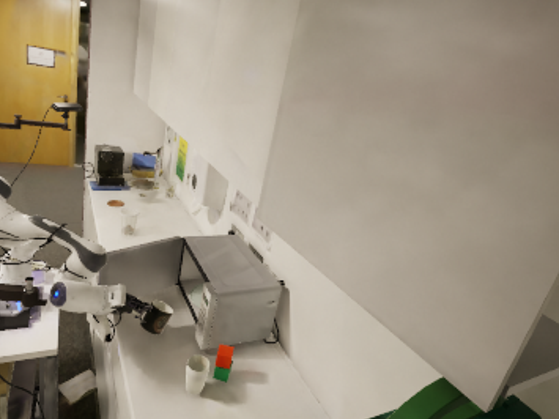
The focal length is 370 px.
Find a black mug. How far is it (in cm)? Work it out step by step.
Position in the image: (156, 326)
Opposite edges: (147, 330), (164, 302)
Size in pixels = √((164 - 147)² + (330 - 302)²) = 33 px
Actual size ≈ 12.2 cm
Depth = focal length × actual size / size in pixels = 370 × 12.2 / 33 = 136.8 cm
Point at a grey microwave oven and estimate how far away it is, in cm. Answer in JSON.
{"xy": [232, 285], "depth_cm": 133.6}
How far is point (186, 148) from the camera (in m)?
2.551
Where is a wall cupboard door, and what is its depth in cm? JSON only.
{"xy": [180, 93], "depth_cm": 171.1}
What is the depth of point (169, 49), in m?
1.896
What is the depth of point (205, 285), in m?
1.309
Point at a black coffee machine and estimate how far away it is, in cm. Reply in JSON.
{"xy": [103, 164], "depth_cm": 268.3}
